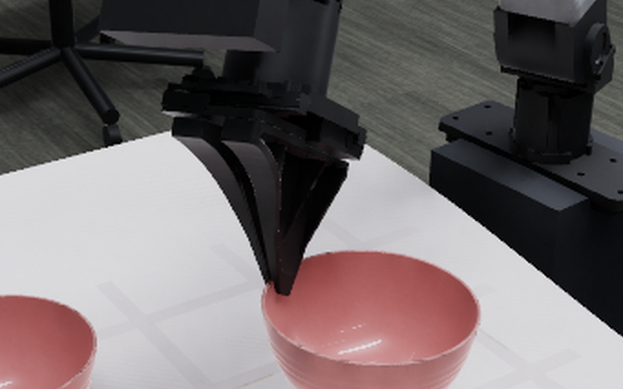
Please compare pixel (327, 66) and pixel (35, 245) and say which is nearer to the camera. Between pixel (327, 66) and pixel (35, 245), the one more in the foreground is pixel (327, 66).
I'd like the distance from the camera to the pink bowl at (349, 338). The camera's distance to the pink bowl at (349, 338) comes out to 74.6 centimeters.
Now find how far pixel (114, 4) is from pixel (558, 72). The direct distance between pixel (558, 72) and pixel (114, 4) works out to 48.3 centimeters.
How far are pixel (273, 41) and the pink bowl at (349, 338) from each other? The 3D distance between pixel (273, 41) and the pink bowl at (349, 338) comes to 21.5 centimeters.
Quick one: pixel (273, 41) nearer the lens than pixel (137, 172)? yes
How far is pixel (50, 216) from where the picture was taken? The range from the camera to pixel (50, 216) is 99.5 centimeters.
